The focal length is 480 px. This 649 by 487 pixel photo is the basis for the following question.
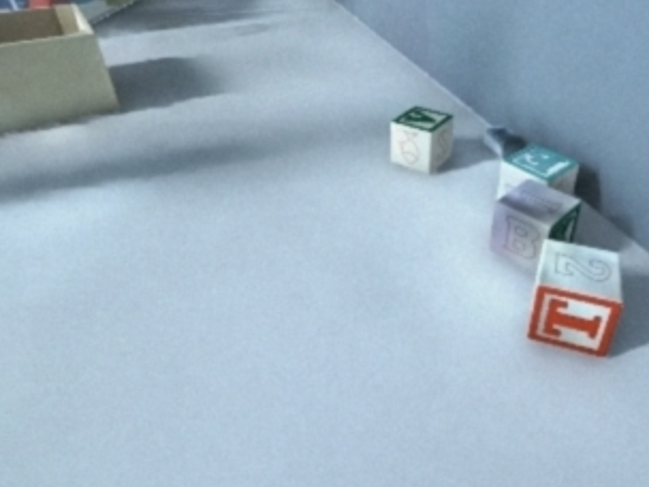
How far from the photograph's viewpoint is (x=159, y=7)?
2.419 ft

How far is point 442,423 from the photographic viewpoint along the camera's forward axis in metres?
0.168

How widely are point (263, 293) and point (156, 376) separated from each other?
0.052 m

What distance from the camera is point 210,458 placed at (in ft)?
0.565

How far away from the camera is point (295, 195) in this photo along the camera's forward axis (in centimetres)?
29.0

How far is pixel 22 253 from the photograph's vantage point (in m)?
0.272

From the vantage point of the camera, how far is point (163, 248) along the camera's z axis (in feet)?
0.861

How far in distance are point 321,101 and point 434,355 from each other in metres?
0.274

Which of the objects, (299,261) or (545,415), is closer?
(545,415)

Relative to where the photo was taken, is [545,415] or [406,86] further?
[406,86]

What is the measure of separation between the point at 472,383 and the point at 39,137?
35.6 cm

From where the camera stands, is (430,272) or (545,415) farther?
(430,272)

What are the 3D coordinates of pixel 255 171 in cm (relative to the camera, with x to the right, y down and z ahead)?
(-4.0, -4.9, 31.6)

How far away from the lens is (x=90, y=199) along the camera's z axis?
0.307m

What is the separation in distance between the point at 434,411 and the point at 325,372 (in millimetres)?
43

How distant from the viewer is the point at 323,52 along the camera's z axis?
20.20 inches

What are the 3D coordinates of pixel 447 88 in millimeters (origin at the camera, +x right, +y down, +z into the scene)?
(113, -139, 398)
